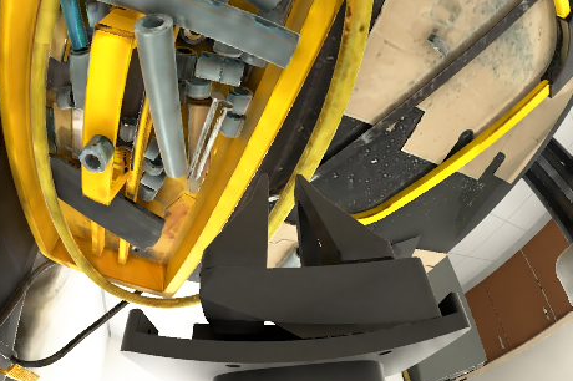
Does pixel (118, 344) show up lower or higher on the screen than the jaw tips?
lower
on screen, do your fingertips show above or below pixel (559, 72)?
below
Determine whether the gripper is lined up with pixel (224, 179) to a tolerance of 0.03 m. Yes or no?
no
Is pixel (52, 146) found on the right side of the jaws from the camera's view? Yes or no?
no
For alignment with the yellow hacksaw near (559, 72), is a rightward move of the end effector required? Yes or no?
yes
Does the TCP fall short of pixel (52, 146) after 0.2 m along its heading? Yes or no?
no
